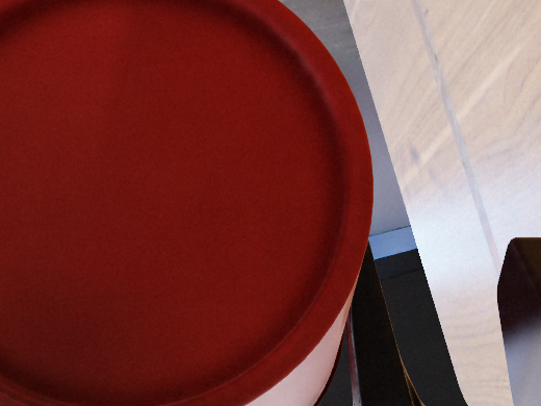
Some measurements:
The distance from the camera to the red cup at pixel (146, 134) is 10 cm.
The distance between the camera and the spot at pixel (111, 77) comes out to 10 cm.
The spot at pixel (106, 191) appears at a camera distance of 10 cm.
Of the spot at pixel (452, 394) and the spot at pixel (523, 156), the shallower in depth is the spot at pixel (523, 156).
